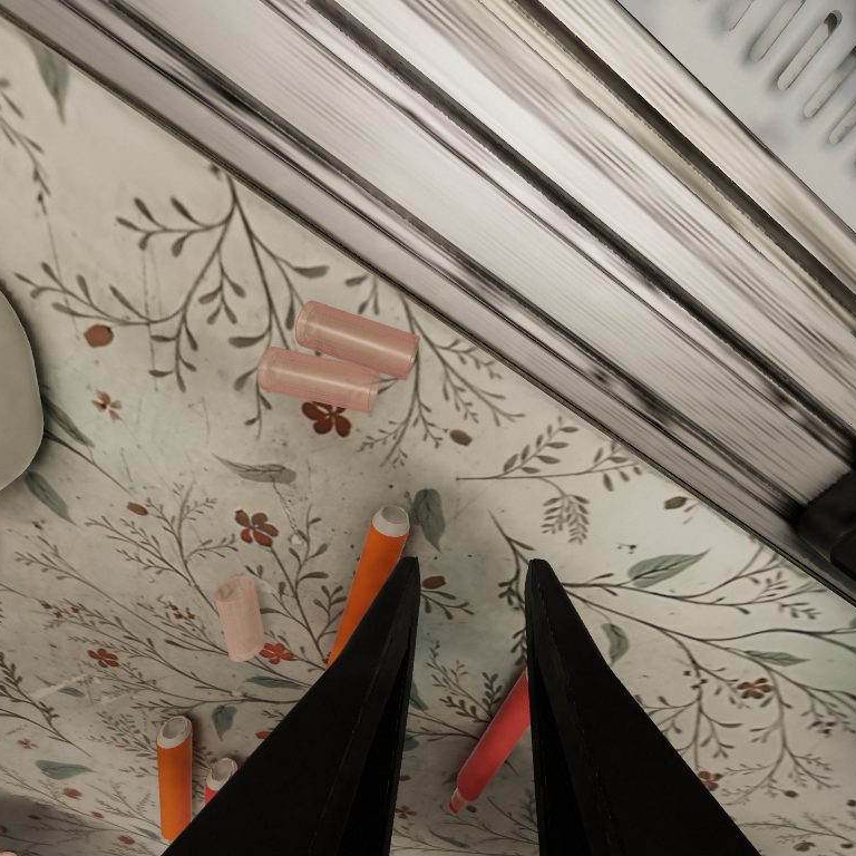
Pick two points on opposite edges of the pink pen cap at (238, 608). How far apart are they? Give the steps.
True size: about 3.8 cm
Edges: (231, 577), (251, 658)
Size in pixels = sqrt((251 - 231)^2 + (658 - 577)^2) = 83 px
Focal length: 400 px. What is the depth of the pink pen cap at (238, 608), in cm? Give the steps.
Distance = focal length * true size / size in pixels = 400 * 3.8 / 83 = 18.3 cm
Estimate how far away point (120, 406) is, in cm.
14.6
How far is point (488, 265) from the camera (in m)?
0.125
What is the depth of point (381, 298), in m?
0.129
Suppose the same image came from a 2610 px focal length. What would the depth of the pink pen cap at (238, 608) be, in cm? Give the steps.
Distance = focal length * true size / size in pixels = 2610 * 3.8 / 83 = 119.5 cm
